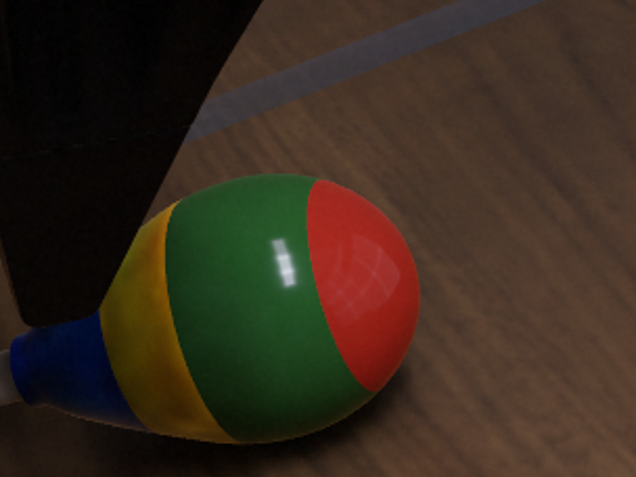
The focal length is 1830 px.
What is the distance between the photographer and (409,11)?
0.56 metres

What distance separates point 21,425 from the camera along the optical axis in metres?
0.43

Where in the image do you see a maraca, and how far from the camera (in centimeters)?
(174, 331), 37.3 centimeters

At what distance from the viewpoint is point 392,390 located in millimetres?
410

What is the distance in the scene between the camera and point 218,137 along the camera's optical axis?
20.83 inches

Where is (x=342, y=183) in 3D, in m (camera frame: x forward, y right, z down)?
(0.490, 0.006, -0.015)

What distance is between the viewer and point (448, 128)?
50.0 cm

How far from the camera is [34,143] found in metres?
0.23

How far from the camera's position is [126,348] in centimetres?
38.1

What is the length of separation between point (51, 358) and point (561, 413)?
11.0 centimetres

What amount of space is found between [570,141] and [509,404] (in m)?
0.11

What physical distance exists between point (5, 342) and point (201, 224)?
0.356 ft

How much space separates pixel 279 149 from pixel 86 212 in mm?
272

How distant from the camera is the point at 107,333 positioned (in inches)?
15.12

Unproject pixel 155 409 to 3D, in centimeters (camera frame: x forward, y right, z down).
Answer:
(38.5, -3.4, 3.6)
